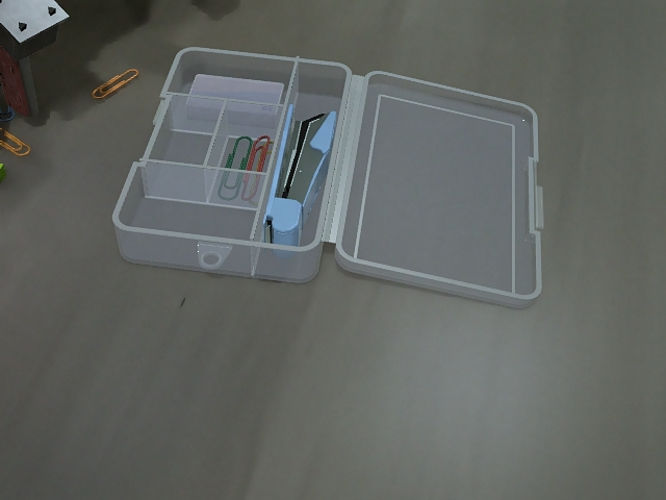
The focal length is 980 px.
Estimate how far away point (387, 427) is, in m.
0.409
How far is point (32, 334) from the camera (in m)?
0.434
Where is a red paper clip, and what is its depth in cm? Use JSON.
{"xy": [251, 163], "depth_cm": 50.9}
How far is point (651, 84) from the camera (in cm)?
57.7
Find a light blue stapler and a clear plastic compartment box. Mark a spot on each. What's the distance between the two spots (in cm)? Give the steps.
Light blue stapler: pixel (309, 140), depth ~ 50.2 cm
Clear plastic compartment box: pixel (454, 199), depth ~ 49.4 cm
Difference in the image plane ~ 7.9 cm
Depth difference = 50.2 - 49.4 = 0.8 cm
Total distance = sqrt(difference in the image plane**2 + depth difference**2) = sqrt(7.9**2 + 0.8**2) = 7.9 cm
